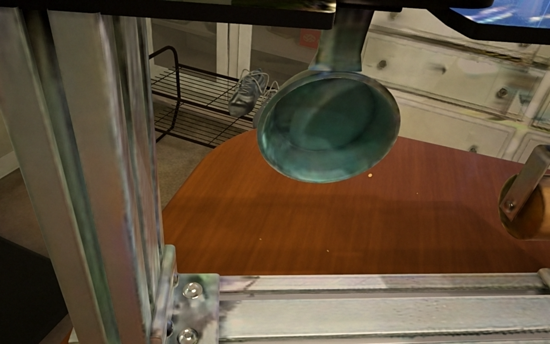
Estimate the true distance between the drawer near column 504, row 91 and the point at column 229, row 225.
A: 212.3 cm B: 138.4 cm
B
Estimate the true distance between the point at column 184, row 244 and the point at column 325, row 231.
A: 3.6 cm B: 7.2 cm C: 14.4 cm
C
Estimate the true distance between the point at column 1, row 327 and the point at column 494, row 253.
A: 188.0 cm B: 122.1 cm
B
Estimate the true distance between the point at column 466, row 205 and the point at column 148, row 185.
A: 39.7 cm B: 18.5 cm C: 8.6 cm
A
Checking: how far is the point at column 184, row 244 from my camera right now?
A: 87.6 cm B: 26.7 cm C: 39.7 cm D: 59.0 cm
C
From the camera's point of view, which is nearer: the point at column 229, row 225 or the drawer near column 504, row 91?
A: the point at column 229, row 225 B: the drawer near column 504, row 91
A
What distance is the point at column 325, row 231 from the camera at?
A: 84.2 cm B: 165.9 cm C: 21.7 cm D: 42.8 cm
D
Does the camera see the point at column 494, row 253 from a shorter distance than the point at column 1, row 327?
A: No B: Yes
B
